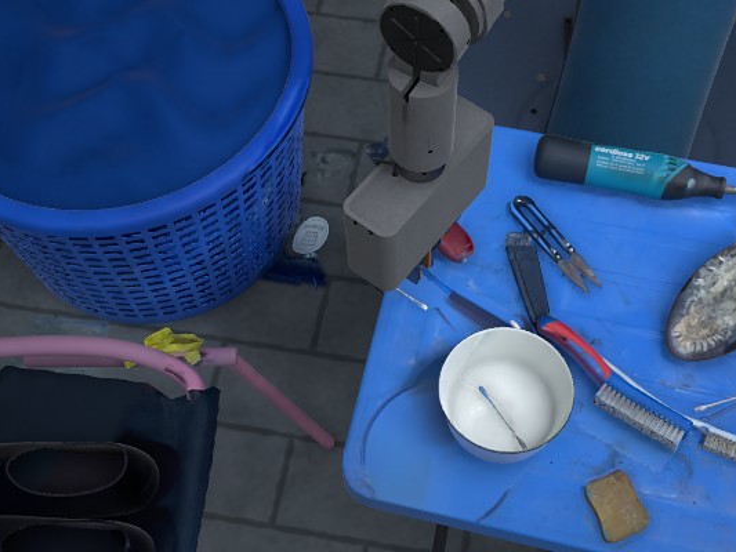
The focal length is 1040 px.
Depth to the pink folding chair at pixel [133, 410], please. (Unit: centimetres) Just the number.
109.8
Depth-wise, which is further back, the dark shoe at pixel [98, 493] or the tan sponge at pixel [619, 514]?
dark shoe
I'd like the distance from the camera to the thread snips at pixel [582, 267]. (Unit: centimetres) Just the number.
97.8
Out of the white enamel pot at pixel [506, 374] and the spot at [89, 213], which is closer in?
white enamel pot at pixel [506, 374]
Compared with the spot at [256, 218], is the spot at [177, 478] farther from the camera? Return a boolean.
false
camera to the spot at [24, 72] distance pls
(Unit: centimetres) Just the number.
138.5
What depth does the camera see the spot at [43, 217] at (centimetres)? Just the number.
122.9
